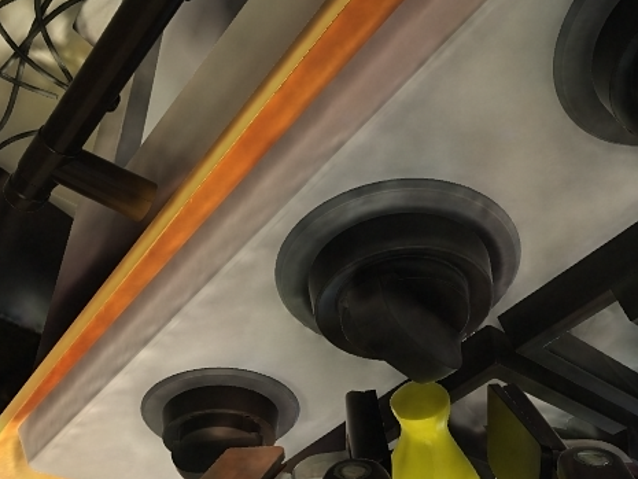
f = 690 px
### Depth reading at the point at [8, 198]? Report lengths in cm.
24.4

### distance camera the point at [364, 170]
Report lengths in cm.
14.7

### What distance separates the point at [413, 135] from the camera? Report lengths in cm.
14.1

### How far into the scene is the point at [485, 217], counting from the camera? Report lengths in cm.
15.6

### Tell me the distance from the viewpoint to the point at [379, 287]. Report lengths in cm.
14.6

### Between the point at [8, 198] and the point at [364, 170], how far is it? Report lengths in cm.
15.2

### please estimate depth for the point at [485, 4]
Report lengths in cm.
12.2

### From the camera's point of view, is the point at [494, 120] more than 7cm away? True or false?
true

